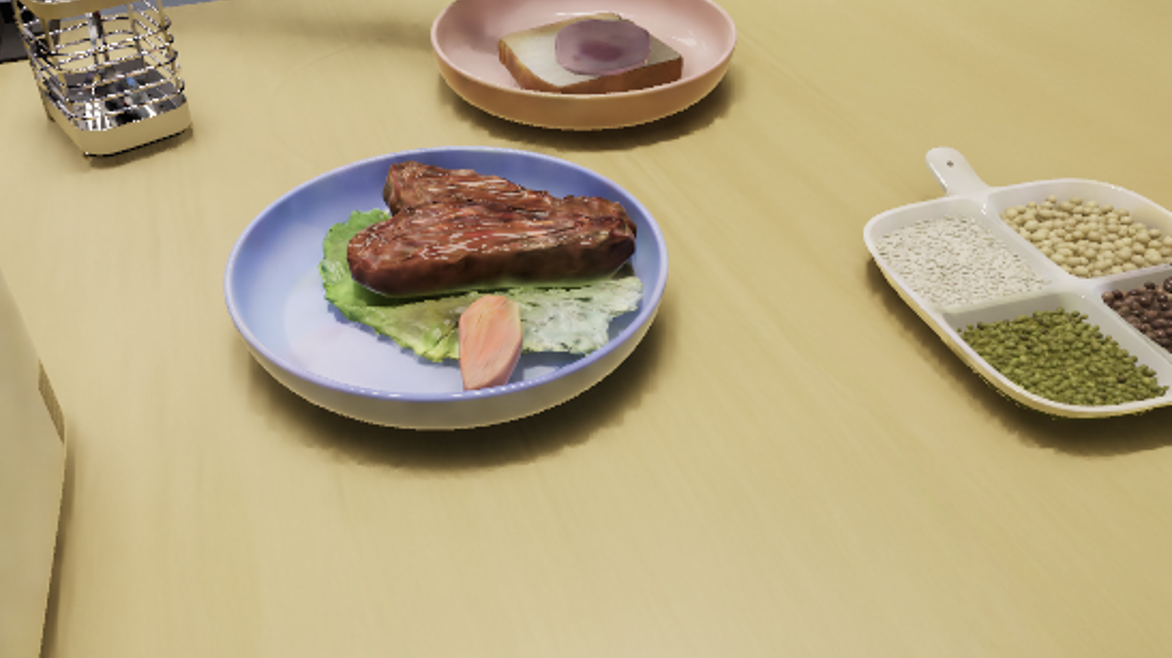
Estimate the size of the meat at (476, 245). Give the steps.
True size ≈ 13.9 cm
Edges: (347, 254), (633, 236)
Apparent size = √((633 - 347)² + (254 - 236)²) = 287 px
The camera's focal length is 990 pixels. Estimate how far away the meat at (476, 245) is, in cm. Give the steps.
Depth = focal length × true size / apparent size = 990 × 13.9 / 287 = 47.9 cm
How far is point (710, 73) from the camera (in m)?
0.624
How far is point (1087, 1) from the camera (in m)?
0.775
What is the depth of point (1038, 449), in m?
0.415
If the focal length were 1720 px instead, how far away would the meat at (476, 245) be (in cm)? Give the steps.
Depth = focal length × true size / apparent size = 1720 × 13.9 / 287 = 83.3 cm
